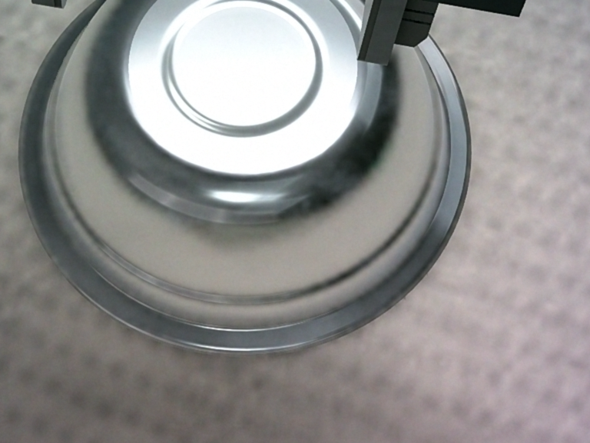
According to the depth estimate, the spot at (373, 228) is 18.0 inches from the camera.
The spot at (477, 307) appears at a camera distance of 18.7 inches.
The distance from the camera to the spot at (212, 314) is 18.2 inches.
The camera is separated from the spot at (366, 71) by 17.7 inches.
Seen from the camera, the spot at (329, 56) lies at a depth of 17.8 inches.
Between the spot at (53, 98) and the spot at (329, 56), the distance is 3.3 inches.
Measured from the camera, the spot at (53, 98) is 19.0 inches away.
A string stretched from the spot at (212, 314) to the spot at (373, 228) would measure 1.9 inches.
